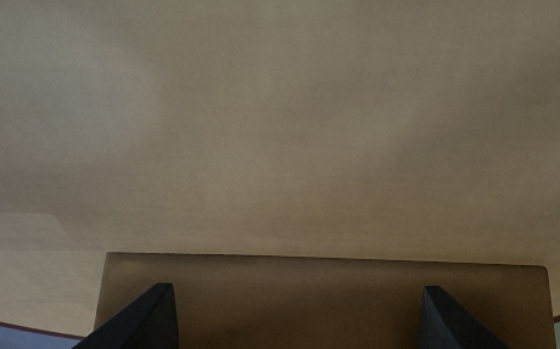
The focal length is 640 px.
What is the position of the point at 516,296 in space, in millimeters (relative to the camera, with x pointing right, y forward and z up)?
(45, 120, -23)

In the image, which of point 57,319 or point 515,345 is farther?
point 57,319

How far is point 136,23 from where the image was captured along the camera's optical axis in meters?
0.072

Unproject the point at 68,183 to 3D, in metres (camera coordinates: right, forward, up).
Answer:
(-0.034, 0.105, -0.001)

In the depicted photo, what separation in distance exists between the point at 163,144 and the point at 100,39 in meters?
0.022

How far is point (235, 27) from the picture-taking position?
0.072m

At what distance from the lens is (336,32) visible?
0.071 m

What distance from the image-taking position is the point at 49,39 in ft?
0.246

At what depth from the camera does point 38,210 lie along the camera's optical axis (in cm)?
11.5

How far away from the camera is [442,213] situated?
10.7 cm

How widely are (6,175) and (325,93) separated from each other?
0.056m

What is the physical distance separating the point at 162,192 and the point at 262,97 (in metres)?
0.032

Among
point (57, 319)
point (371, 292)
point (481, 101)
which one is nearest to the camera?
point (481, 101)

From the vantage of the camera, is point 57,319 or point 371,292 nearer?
point 371,292

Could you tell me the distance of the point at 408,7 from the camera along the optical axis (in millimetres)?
67

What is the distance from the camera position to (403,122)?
0.085 meters

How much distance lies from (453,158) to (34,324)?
0.423 ft

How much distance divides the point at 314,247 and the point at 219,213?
2.2cm

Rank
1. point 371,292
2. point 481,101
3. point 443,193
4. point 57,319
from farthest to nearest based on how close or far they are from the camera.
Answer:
point 57,319, point 371,292, point 443,193, point 481,101

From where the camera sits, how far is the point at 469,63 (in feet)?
0.243

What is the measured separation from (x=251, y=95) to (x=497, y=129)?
3.3cm

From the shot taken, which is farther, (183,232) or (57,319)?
(57,319)

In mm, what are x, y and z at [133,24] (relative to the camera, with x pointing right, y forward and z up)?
(-16, 72, 17)
